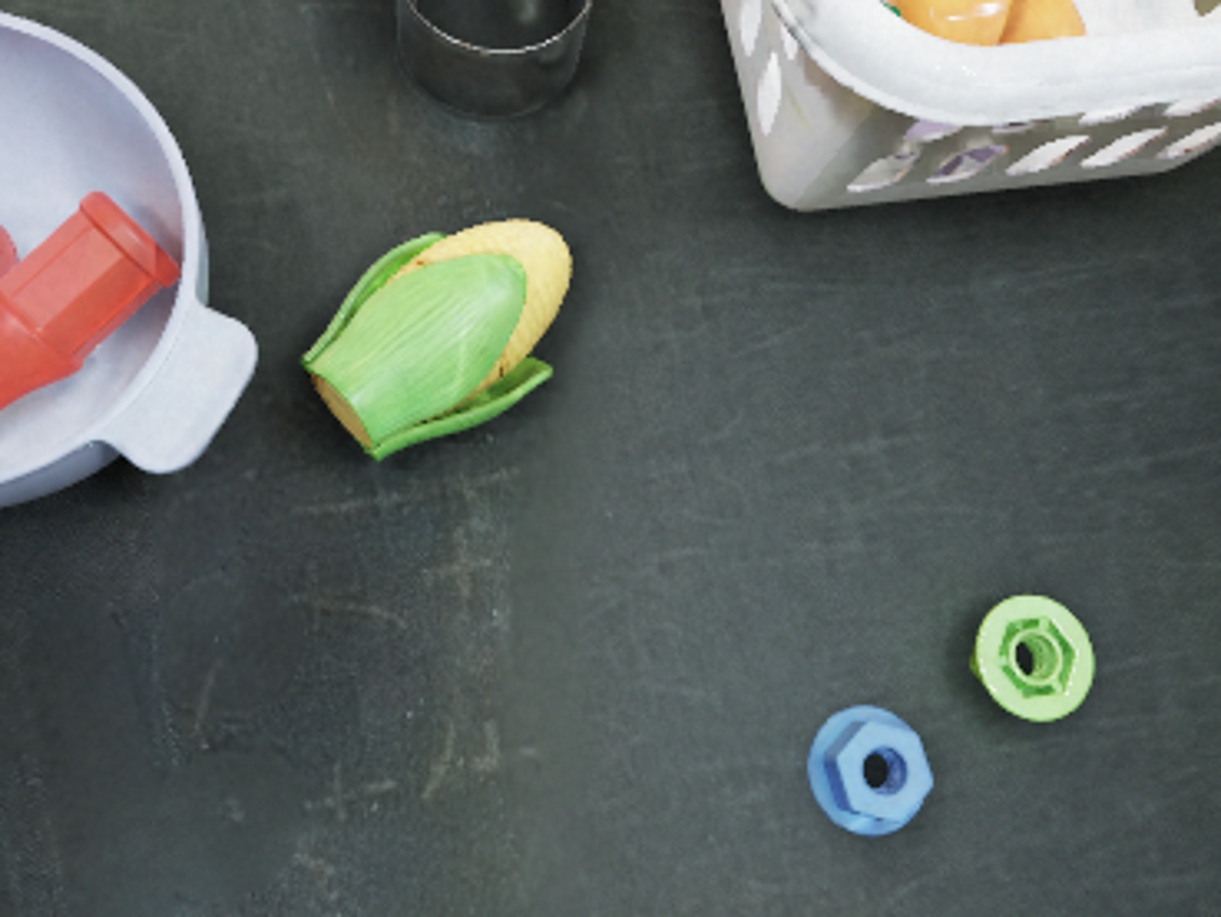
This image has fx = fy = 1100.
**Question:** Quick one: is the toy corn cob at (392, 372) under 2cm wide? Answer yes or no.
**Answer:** No.

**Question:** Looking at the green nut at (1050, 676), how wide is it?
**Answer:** About 3.4cm.

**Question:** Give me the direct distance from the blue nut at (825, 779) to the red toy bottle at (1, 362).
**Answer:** They're about 23.8cm apart.

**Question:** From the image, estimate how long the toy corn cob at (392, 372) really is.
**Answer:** 5.5cm, roughly.

